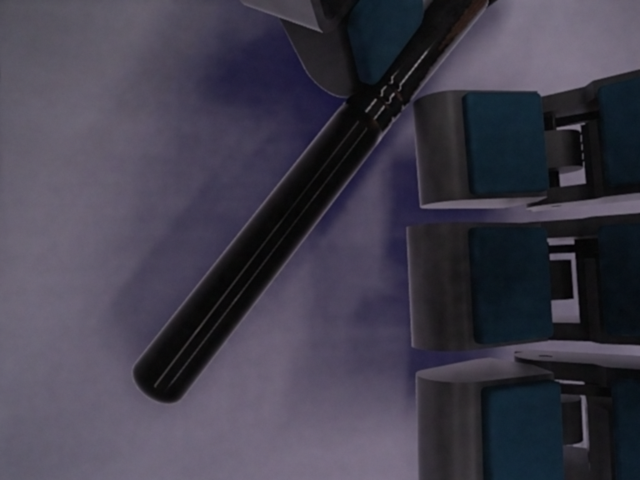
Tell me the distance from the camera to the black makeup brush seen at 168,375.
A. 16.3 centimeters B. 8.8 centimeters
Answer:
B
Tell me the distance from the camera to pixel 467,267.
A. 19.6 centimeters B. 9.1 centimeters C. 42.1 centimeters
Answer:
B
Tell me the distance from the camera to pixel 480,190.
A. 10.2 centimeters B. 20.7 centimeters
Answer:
A
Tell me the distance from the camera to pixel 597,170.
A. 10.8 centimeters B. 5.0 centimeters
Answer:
A
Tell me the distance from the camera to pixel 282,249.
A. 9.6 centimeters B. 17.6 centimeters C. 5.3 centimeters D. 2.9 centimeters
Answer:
A
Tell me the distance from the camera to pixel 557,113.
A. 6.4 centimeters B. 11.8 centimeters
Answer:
B
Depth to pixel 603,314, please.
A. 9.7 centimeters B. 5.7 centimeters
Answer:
A
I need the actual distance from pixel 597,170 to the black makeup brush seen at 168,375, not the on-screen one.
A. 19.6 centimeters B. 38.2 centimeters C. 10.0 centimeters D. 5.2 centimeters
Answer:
C
